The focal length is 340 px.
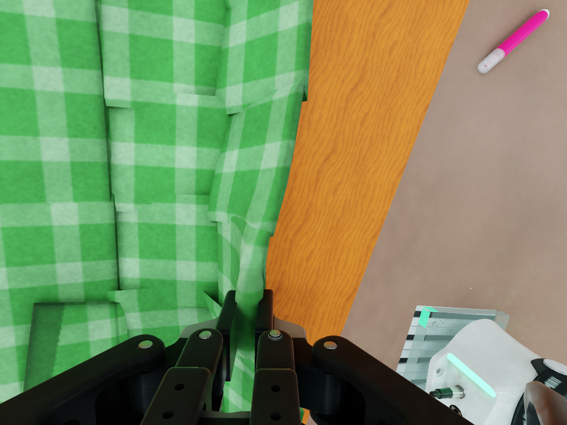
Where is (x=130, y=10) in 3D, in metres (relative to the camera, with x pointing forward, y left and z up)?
(0.209, 0.094, 0.123)

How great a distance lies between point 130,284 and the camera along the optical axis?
0.785ft

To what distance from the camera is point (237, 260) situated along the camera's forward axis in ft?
0.623

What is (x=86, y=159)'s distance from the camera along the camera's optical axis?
8.40 inches

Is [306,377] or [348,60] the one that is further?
[348,60]

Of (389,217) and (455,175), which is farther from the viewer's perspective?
(455,175)

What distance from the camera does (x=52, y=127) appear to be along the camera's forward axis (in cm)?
20.3

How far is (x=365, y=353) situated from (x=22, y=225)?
0.213m

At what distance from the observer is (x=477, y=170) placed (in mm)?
506

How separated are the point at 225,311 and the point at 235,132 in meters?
0.122

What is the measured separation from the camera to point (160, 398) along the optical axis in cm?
8.3

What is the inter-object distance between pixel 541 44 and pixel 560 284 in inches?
17.52

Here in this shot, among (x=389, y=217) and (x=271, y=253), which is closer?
(x=271, y=253)

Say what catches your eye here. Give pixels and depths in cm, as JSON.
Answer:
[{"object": "pink pen", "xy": [531, 27], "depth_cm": 46.3}]

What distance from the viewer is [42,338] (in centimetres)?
22.2

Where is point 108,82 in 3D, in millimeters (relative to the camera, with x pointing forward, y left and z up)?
(210, 108, 80)

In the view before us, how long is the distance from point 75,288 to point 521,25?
619mm

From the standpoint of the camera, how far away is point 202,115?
22.5 centimetres
